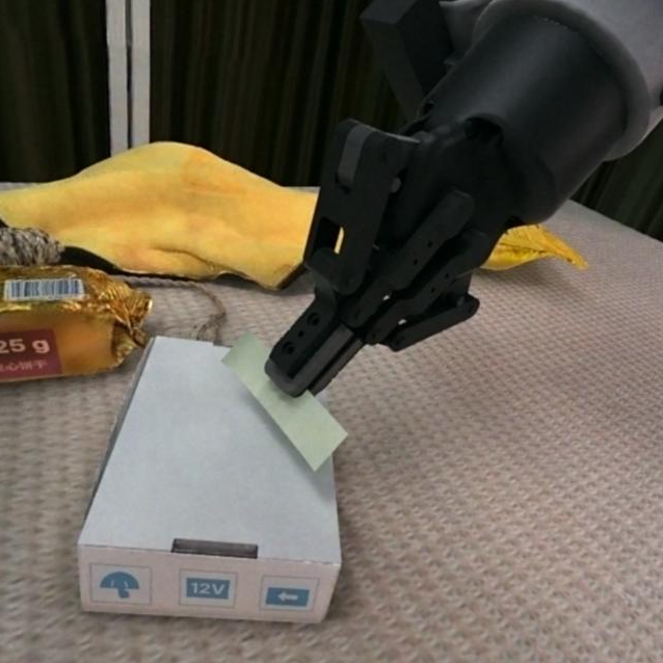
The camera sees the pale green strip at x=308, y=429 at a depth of 21.1 centimeters.
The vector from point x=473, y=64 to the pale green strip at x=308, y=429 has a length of 15.8 centimeters.
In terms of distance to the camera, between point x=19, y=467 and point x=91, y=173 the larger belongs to point x=91, y=173.
